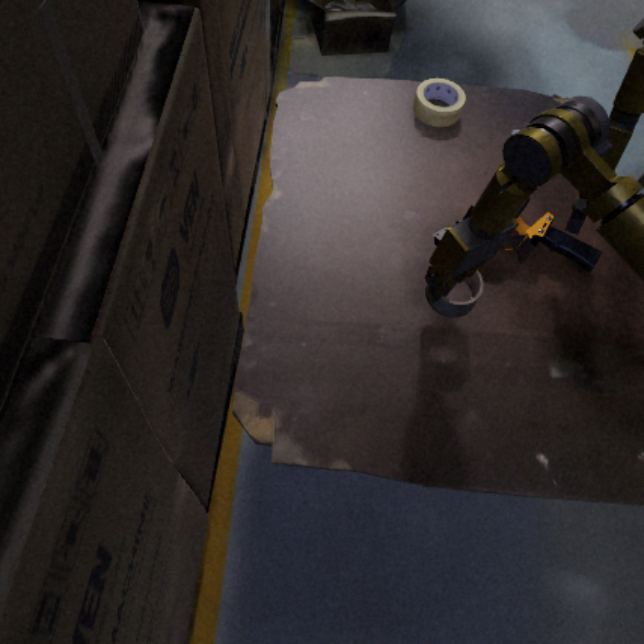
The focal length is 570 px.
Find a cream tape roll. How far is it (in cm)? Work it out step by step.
Location: (442, 89)
Edge pixels: (415, 95), (461, 110)
Size in pixels = √((461 − 415)² + (110 − 95)²) = 48 px
True size ≈ 10.5 cm
Distance from the camera = focal length × true size ÷ size in pixels = 570 × 10.5 ÷ 48 = 124.7 cm
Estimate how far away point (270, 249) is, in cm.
109.2
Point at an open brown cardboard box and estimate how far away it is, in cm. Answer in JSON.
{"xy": [370, 8], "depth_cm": 255.6}
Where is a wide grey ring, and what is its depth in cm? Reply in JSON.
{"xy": [477, 287], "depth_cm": 95.7}
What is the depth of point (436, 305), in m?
0.951
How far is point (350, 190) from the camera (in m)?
1.178
